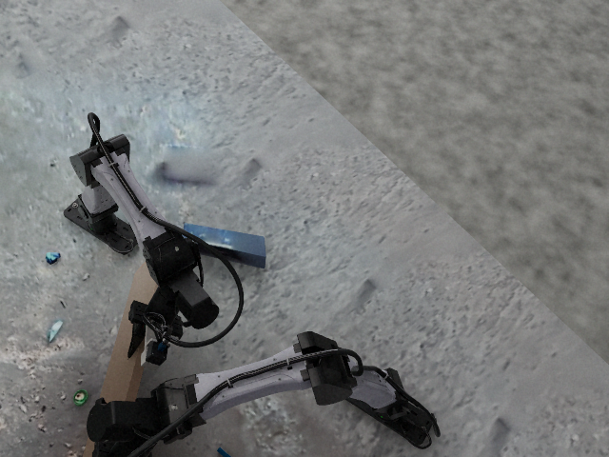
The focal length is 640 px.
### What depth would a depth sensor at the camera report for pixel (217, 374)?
1010 mm.

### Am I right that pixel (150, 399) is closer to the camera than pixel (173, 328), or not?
Yep.

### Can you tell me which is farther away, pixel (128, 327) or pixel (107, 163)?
Pixel (128, 327).

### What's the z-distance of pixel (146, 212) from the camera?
1115 mm.

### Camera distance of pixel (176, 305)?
1151 mm.

